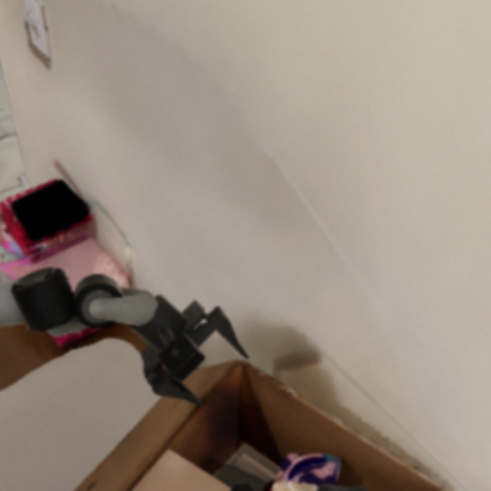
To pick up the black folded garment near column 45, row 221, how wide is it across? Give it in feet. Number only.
0.4
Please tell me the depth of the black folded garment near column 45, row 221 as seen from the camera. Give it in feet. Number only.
4.8
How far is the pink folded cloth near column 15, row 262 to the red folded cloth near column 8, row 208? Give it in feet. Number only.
0.4
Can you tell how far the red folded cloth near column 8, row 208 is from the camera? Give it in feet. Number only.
4.9
